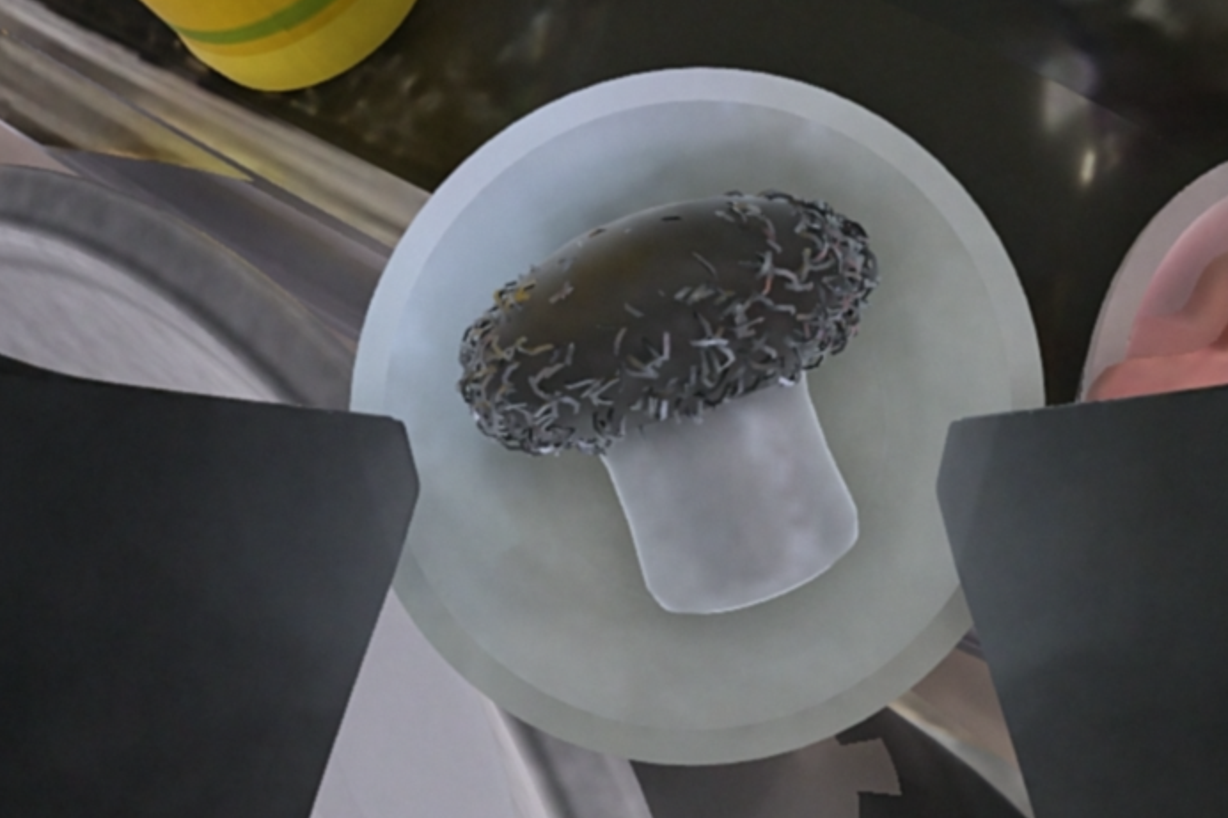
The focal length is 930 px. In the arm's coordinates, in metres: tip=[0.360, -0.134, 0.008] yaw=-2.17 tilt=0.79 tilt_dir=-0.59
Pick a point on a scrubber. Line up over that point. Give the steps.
Scrubber: pixel (726, 281)
Where the gripper would land: (679, 459)
Offset right in the image ≈ 0.007 m
Offset up in the image ≈ 0.020 m
Image right, in the arm's axes = (cos(yaw), sin(yaw)) = (cos(-2.17), sin(-2.17)) = (-0.564, -0.826)
Image up, in the arm's axes = (-sin(yaw), cos(yaw)) = (0.826, -0.564)
Move = offset right × image right + offset up × image up = 0.007 × (-0.564, -0.826) + 0.020 × (0.826, -0.564) = (0.013, -0.017) m
New position = tip + move = (0.360, -0.134) + (0.013, -0.017) = (0.373, -0.151) m
Length of the move = √(0.013² + (-0.017)²) = 0.021 m
Lined up already (within 0.02 m)? 0.021 ≥ 0.02, so no
